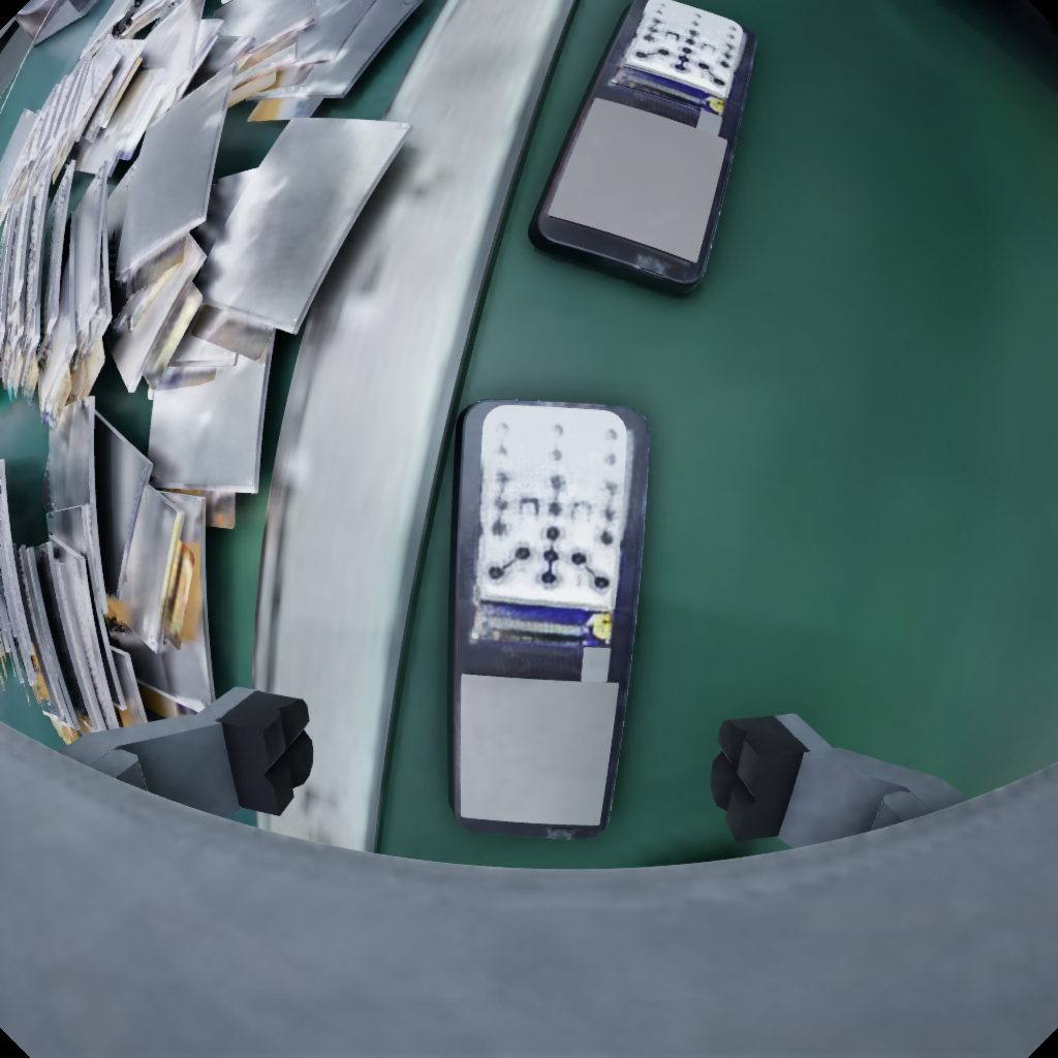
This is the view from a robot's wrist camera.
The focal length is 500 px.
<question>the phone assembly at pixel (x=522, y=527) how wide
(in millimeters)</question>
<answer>50 millimeters</answer>
